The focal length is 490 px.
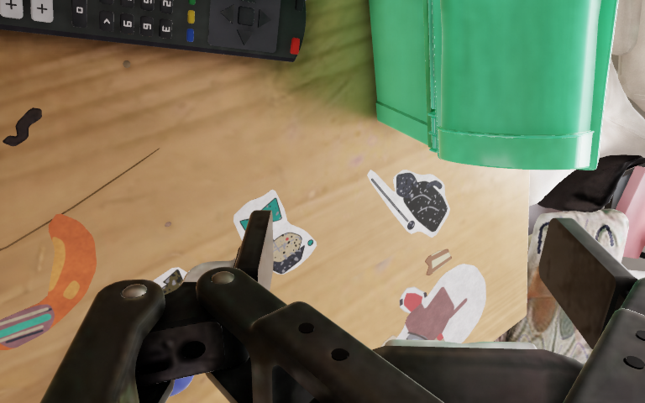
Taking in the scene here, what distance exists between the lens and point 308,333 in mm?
87

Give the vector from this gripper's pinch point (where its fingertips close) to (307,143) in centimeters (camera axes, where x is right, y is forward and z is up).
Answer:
(-3.7, 12.8, 4.0)

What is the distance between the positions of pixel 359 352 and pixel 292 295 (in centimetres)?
24.8

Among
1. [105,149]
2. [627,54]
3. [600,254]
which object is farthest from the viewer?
[627,54]

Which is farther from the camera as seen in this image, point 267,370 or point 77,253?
point 77,253

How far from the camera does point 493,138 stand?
0.213m

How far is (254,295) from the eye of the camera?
10.4cm

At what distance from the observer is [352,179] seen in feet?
1.063

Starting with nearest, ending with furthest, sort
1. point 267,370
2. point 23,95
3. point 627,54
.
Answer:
point 267,370, point 23,95, point 627,54

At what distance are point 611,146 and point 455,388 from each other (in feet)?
3.990

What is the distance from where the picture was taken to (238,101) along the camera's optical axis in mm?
262

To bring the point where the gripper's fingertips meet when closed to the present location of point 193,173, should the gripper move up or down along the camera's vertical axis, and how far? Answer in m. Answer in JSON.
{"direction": "up", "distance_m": 0.020}

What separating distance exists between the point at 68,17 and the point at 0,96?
0.045 meters

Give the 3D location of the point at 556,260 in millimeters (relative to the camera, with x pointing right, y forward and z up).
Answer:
(70, 147, -18)

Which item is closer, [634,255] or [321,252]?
[321,252]

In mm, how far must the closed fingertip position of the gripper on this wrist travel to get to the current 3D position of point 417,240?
220

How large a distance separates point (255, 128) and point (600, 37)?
169 mm

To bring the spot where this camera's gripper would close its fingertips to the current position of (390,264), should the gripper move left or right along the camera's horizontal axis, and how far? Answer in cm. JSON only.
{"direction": "right", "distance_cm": 2.3}

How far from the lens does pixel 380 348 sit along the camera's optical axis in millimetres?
94

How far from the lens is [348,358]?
0.266 feet

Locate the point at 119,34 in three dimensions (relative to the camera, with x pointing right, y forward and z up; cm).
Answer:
(-8.5, 20.6, 7.0)

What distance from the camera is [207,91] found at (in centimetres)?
25.0

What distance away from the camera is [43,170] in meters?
0.220

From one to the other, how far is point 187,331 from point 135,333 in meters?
0.014

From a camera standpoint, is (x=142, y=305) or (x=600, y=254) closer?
(x=142, y=305)

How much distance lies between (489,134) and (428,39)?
64 mm

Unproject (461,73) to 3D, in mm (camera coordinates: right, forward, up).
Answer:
(59, 209, 54)
